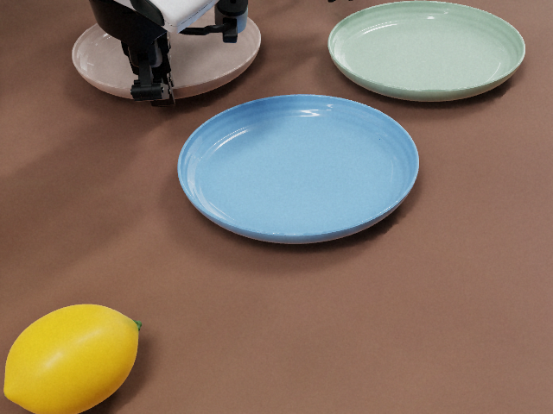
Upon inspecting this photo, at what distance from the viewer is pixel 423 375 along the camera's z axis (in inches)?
19.07

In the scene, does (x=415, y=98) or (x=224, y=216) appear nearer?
(x=224, y=216)

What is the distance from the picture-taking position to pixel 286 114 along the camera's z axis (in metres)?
0.71

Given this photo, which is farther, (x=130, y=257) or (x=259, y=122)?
(x=259, y=122)

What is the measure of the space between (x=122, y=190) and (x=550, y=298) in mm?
355

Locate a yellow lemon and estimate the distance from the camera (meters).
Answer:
[103, 341], 0.445 meters

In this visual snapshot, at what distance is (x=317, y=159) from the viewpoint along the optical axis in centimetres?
66.5

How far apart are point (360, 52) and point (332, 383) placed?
440 mm

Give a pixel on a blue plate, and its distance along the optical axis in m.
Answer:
[264, 153], 0.675 m

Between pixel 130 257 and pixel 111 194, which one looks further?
pixel 111 194

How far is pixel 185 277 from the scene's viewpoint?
0.56 metres

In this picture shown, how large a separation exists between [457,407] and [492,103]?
0.36m

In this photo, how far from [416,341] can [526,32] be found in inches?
18.96

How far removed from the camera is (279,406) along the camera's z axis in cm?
47.1

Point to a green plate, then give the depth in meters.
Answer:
(424, 70), 0.781 meters

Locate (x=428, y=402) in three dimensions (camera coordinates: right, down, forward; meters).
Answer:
(0.094, 0.121, 0.468)

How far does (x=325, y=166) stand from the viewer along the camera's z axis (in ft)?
2.16

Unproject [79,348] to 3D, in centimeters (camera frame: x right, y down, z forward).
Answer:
(-11.3, 8.1, 43.6)

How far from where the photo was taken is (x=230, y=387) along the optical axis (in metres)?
0.48

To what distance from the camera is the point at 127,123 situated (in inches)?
28.88
